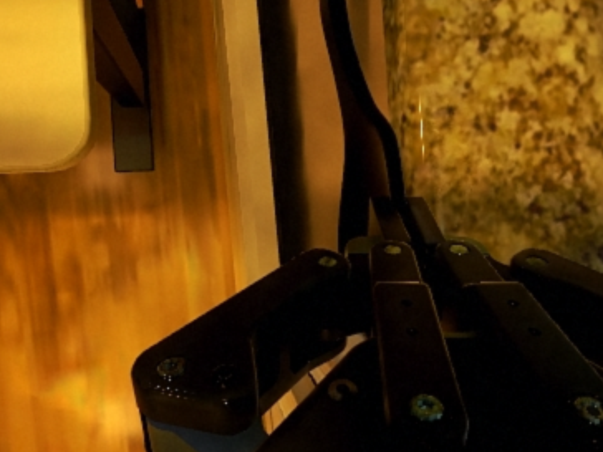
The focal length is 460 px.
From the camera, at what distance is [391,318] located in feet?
0.30

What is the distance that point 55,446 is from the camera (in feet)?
3.55

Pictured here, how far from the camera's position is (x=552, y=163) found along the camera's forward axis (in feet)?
0.84

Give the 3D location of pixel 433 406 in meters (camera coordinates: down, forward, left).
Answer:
(0.028, 0.072, -0.020)

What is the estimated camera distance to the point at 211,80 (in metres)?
1.08

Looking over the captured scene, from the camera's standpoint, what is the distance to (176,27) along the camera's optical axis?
1052 mm

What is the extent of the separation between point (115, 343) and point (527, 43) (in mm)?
1068

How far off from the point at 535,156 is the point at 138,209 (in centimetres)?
95.9

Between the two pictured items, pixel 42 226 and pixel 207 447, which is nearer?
pixel 207 447

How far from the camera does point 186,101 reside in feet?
3.52

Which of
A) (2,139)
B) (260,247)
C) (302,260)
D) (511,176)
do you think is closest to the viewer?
(302,260)

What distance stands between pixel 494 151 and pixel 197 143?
3.020 ft

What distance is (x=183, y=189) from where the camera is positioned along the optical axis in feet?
3.58

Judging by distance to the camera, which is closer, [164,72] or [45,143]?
[45,143]

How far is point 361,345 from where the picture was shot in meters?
0.10

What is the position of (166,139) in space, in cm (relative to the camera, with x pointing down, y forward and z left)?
(-20.0, 107.1, 31.0)

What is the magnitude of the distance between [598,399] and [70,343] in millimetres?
1163

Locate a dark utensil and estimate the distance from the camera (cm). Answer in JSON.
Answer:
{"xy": [373, 166], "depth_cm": 19.2}
